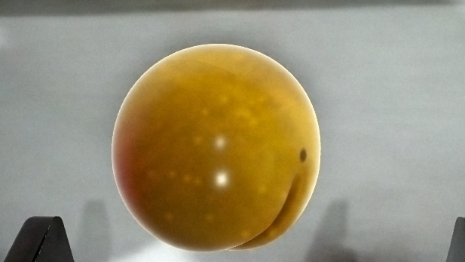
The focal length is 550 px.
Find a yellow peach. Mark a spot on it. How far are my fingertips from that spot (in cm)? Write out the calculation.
Where the fingertips would meet: at (260, 200), depth ≈ 13.4 cm
Yellow peach: at (185, 134), depth ≈ 13.0 cm
Forward = object depth - fingertip depth = 13.0 - 13.4 = -0.4 cm
Right of the fingertips ≈ -1.8 cm
Down from the fingertips ≈ -1.7 cm
Distance = √(forward² + right² + down²) = √((-0.4)² + (-1.8)² + (-1.7)²) = 2.5 cm
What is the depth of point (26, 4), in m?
0.17
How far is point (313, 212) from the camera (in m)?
0.22
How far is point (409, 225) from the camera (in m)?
0.22
